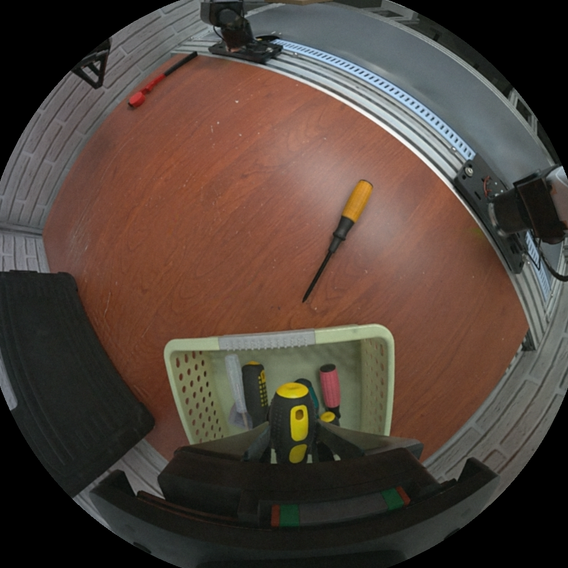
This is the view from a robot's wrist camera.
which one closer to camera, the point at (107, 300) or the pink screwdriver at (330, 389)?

pink screwdriver at (330, 389)

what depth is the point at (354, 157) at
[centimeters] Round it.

23

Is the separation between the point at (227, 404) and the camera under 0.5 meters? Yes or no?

Yes

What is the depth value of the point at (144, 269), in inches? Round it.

10

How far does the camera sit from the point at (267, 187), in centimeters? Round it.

25

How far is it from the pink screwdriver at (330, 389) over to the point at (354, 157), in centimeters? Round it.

29

